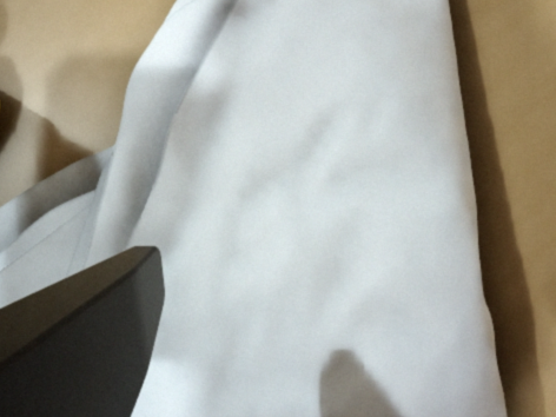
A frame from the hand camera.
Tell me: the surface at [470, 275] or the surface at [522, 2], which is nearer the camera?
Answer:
The surface at [470, 275]
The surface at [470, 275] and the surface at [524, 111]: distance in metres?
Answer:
About 0.054 metres
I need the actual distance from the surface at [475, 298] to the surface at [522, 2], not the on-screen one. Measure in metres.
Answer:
About 0.088 metres
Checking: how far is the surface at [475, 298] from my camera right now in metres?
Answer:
About 0.137 metres
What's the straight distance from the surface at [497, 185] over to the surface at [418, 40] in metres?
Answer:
About 0.042 metres
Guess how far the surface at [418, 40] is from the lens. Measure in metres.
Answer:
About 0.157 metres
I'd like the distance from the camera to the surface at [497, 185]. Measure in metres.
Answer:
About 0.163 metres
